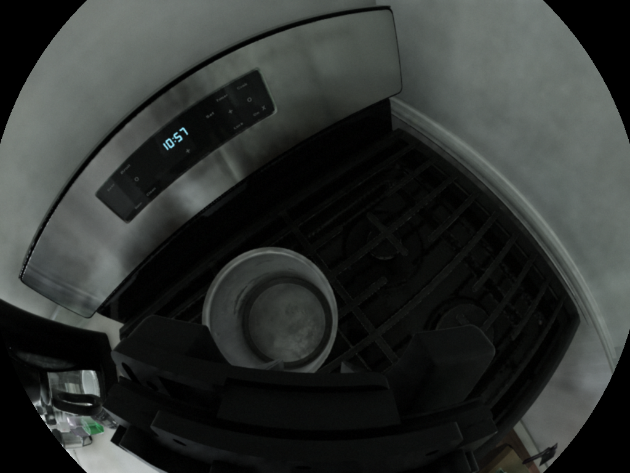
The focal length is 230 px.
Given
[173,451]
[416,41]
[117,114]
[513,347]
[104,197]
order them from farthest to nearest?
1. [416,41]
2. [513,347]
3. [117,114]
4. [104,197]
5. [173,451]

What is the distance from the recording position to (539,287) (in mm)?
255

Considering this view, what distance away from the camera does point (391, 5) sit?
0.259 m

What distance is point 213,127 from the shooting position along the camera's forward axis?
23.4 cm

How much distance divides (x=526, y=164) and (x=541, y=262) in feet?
0.566

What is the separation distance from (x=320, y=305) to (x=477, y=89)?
1.462 feet

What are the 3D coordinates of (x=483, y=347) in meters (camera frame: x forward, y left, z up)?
(0.037, -0.038, -0.025)

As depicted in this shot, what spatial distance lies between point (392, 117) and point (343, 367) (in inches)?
23.42

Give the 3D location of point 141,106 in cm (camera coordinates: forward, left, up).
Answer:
(16.6, 18.9, 14.2)

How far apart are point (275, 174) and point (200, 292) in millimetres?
232

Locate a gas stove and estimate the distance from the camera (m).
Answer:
[250,227], 0.367 m

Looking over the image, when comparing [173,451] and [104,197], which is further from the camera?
[104,197]

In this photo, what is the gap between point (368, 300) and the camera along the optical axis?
34.4 centimetres

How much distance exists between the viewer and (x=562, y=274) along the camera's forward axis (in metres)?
0.262

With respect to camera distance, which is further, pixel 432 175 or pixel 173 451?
pixel 432 175

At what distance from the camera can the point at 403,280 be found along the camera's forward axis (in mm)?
342

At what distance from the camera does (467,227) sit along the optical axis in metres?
0.336

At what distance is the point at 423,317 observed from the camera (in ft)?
1.033
